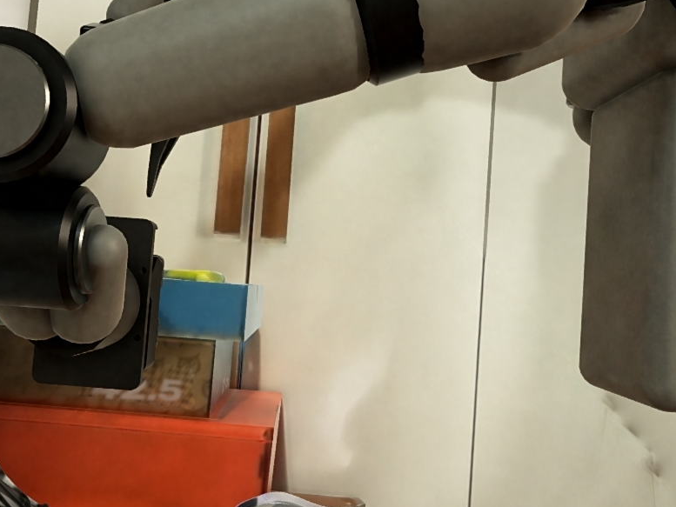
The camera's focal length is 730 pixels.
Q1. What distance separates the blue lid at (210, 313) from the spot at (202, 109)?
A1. Roughly 26.1 centimetres.

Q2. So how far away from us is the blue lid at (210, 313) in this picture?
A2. Roughly 53.3 centimetres.

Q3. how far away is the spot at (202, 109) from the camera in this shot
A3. Roughly 29.7 centimetres.

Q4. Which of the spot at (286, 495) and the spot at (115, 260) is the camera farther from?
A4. The spot at (286, 495).

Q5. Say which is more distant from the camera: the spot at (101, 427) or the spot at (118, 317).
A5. The spot at (101, 427).

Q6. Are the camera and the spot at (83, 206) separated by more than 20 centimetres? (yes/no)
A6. Yes.

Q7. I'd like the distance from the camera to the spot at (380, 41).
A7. Roughly 29.1 centimetres.

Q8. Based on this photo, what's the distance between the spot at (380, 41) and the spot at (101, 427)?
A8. Roughly 60.5 centimetres.

